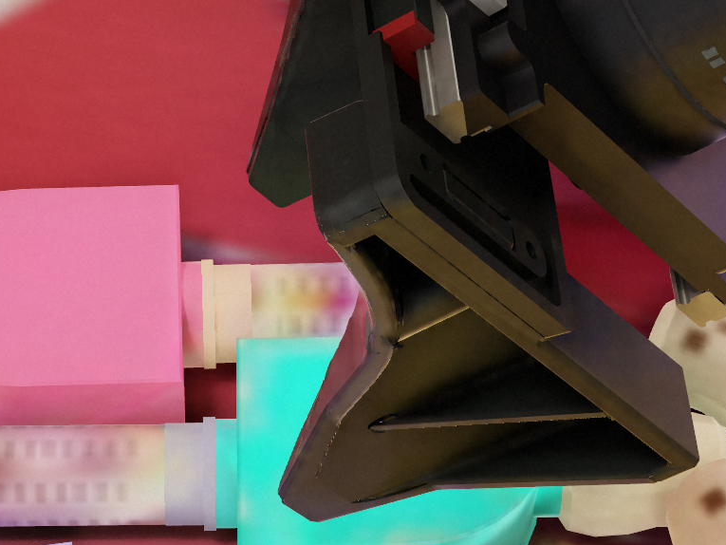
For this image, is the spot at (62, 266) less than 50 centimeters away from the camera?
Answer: Nope
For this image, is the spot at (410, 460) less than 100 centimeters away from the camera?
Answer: Yep
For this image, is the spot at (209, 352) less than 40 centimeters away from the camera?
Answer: Nope
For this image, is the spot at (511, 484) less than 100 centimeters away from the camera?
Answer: Yep
